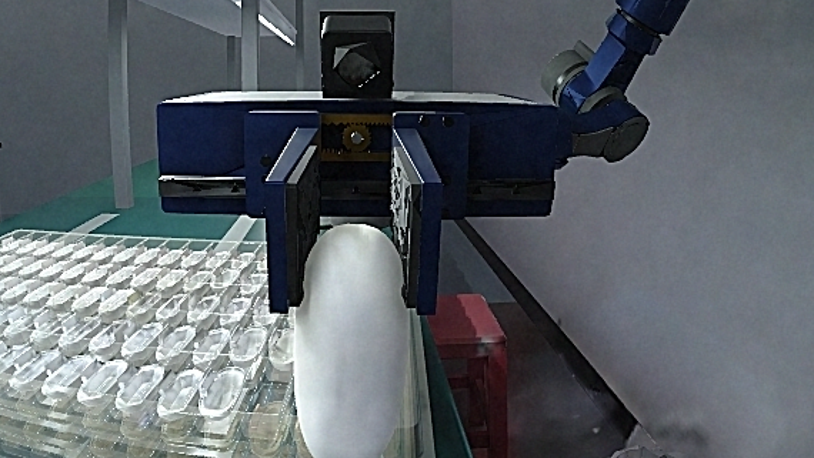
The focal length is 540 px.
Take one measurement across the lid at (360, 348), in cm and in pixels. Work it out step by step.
Physical size ~ 2.4 cm
Edge pixels: (294, 348), (408, 348)
Size in the image = 408 - 294 = 114 px
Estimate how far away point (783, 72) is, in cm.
78.2
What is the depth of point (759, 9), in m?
0.833
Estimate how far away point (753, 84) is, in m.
0.877
